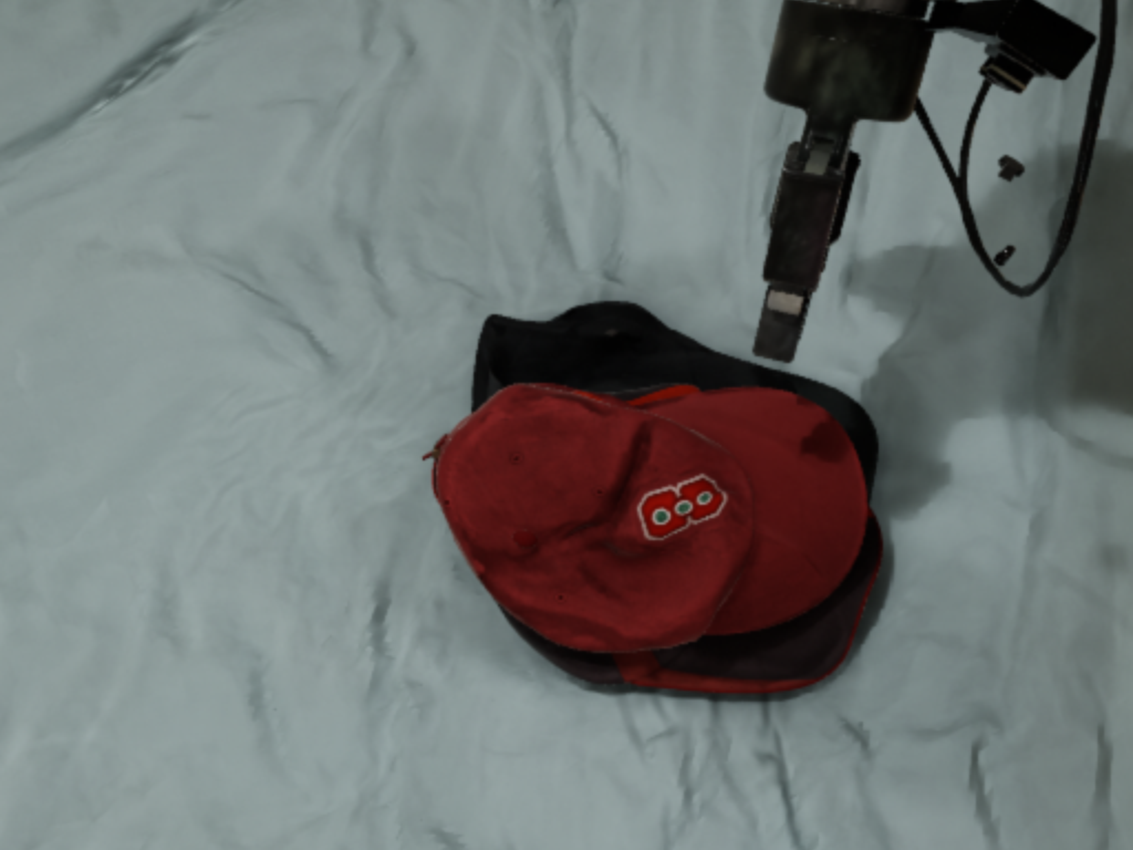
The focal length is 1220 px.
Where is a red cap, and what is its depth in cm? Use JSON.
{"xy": [587, 561], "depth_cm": 73.1}
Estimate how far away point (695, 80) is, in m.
1.035
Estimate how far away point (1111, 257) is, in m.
0.835
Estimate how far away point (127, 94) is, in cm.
115.4
